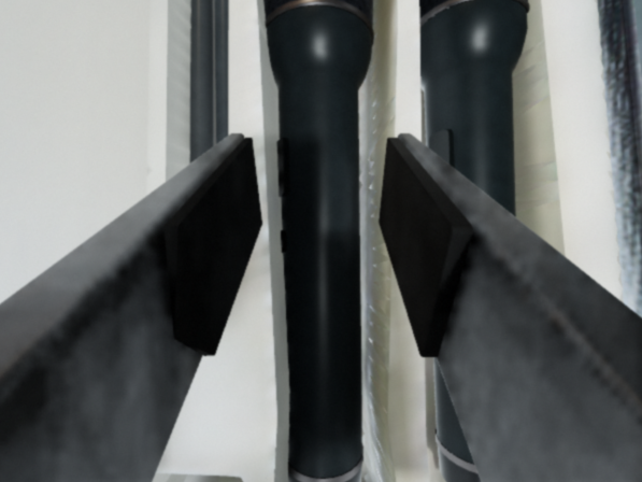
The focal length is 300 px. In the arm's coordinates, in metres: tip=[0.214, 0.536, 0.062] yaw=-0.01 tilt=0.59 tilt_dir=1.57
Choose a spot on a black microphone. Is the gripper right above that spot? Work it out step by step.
Black microphone: at (313, 127)
Where the gripper would land: (322, 194)
Error right in the image ≈ -0.003 m
Error up in the image ≈ 0.026 m
Image right, in the arm's axes = (cos(yaw), sin(yaw)) = (cos(-0.01), sin(-0.01)) = (1.000, -0.010)
Image up, in the arm's axes = (-sin(yaw), cos(yaw)) = (0.010, 1.000)
Move = error right × image right + error up × image up = -0.003 × (1.000, -0.010) + 0.026 × (0.010, 1.000) = (-0.003, 0.026) m
Target = tip + move = (0.214, 0.536) + (-0.003, 0.026) = (0.211, 0.562) m
Length of the move = √((-0.003)² + 0.026²) = 0.026 m
Lined up (within 0.02 m)? 0.026 ≥ 0.02, so no
